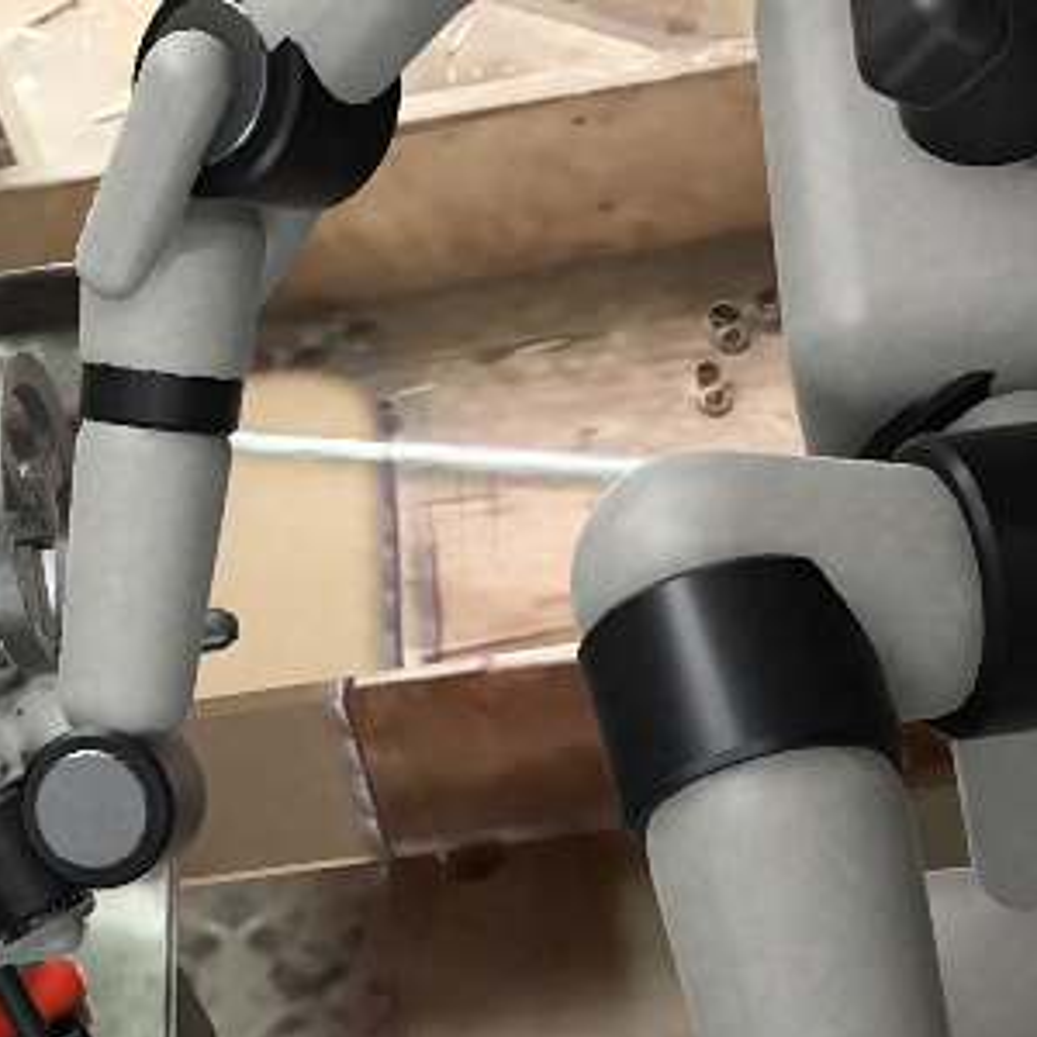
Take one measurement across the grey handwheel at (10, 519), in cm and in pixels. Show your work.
Physical span ≈ 12.8 cm
Edges: (1, 642), (23, 349)
Apparent span = √((23 − 1)² + (642 − 349)²) = 294 px
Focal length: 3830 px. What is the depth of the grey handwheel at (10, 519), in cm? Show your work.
Distance from the camera = focal length × physical span / apparent span = 3830 × 12.8 / 294 = 166.7 cm
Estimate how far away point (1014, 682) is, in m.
1.154
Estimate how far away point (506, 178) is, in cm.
256.7
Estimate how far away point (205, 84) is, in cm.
141.5
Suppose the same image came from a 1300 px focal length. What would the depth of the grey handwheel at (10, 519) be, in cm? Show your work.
Distance from the camera = focal length × physical span / apparent span = 1300 × 12.8 / 294 = 56.6 cm
